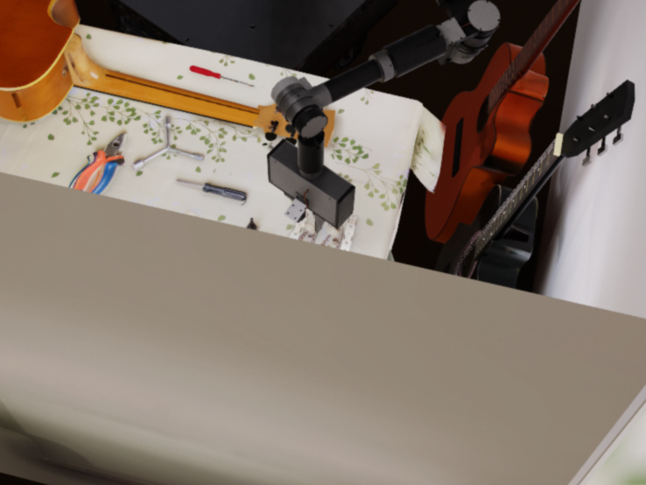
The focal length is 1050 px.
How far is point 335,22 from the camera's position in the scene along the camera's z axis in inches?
99.63

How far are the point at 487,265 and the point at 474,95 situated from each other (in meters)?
0.534

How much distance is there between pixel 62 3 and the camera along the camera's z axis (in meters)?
2.032

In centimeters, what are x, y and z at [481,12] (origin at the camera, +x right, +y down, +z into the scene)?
(26.0, -37.6, 172.5)

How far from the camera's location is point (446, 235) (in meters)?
2.517

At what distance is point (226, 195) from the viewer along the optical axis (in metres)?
1.921

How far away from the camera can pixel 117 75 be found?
6.654ft

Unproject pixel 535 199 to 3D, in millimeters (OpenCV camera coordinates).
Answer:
(441, -90, 2195)

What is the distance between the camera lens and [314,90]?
1.633 m

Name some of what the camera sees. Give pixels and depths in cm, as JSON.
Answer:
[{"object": "black acoustic guitar", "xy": [499, 236], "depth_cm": 209.5}, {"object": "orange acoustic guitar", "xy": [505, 110], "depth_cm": 231.6}]

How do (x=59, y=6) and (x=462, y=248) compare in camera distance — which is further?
(x=462, y=248)

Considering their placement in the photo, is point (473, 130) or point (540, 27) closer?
point (540, 27)

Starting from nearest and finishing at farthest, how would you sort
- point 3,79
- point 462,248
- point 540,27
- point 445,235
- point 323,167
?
1. point 323,167
2. point 3,79
3. point 540,27
4. point 462,248
5. point 445,235

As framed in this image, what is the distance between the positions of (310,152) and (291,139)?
29.9 cm

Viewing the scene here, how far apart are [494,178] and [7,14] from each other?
3.656ft

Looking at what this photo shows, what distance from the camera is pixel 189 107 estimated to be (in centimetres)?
200.3

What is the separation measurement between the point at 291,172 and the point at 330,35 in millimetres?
871

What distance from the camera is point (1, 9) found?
1999 millimetres
